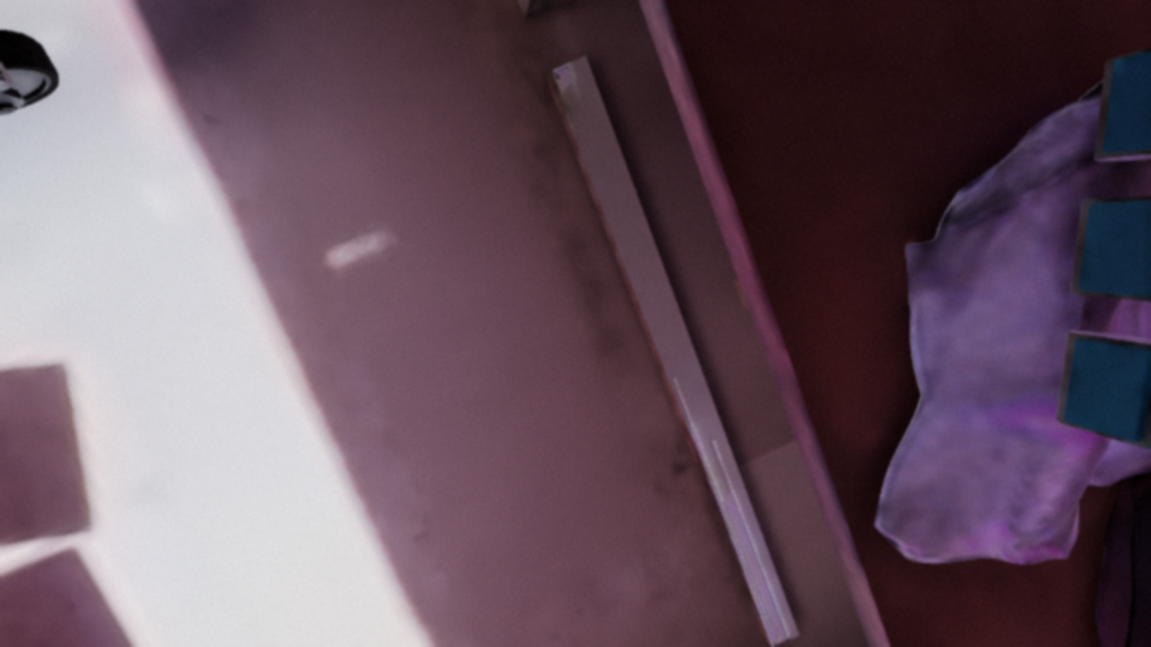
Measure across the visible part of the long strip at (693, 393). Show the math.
Physical size ≈ 101.1 cm
Edges: (565, 64), (789, 640)
Apparent size = √((789 - 565)² + (640 - 64)²) = 618 px
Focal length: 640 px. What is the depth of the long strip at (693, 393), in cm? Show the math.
Depth = focal length · physical size / apparent size = 640 · 101.1 / 618 = 104.7 cm
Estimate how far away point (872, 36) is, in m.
0.212
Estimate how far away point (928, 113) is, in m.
0.218
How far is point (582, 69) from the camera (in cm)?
93.5
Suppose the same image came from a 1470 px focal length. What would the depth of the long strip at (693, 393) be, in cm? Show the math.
Depth = focal length · physical size / apparent size = 1470 · 101.1 / 618 = 240.5 cm
